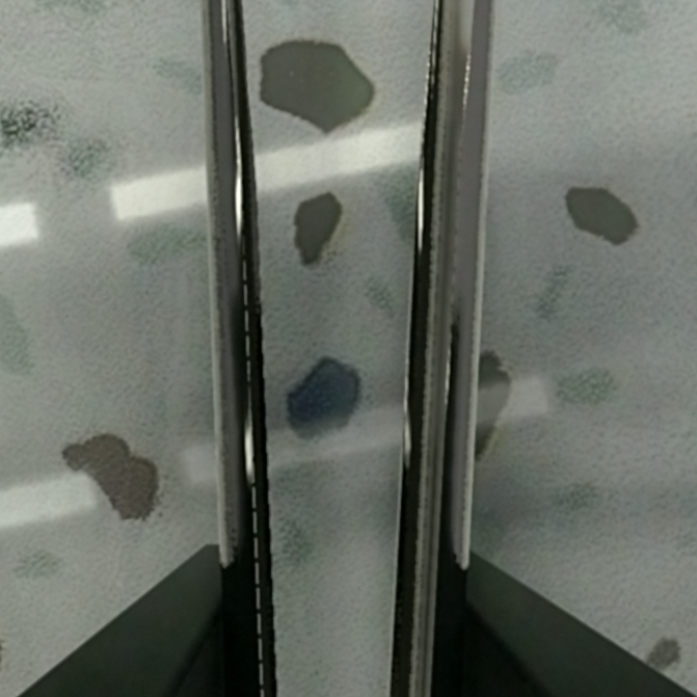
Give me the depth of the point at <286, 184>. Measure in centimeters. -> 11.7
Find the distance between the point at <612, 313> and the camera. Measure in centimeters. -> 12.4
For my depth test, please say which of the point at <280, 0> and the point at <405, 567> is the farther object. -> point at <280, 0>
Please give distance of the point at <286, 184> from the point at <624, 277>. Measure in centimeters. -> 6.3
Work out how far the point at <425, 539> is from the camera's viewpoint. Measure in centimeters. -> 7.5
